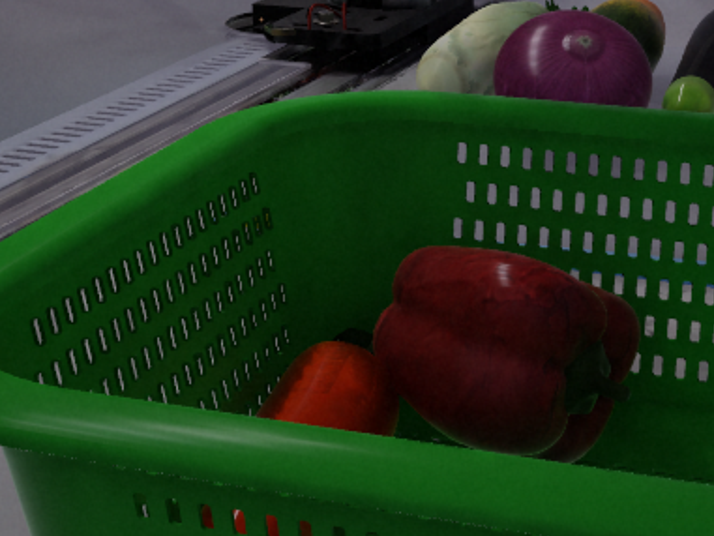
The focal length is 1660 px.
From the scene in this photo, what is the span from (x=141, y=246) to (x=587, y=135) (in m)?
0.149

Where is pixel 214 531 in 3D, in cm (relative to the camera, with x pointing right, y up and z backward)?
(-2.8, -5.2, -32.9)

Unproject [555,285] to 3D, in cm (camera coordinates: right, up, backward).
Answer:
(5.4, -0.5, -45.2)

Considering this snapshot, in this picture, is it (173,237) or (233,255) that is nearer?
(173,237)

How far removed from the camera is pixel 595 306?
18.09 inches

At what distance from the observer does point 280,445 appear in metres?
0.296

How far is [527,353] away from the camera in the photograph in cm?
45.2

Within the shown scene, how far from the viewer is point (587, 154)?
0.506 m

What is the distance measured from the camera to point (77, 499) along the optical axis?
33.9cm

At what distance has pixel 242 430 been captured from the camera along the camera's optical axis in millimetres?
302

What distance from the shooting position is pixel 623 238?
50.6cm

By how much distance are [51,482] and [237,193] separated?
158mm

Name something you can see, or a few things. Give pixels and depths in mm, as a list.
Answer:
- green plastic basket (75, 465): 334 mm
- red bell pepper (538, 373): 451 mm

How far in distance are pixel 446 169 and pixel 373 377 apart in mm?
82

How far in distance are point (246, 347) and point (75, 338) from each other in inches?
3.46

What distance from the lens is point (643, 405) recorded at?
0.511 meters

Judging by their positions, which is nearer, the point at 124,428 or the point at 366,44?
the point at 124,428

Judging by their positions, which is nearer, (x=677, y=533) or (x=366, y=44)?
(x=677, y=533)
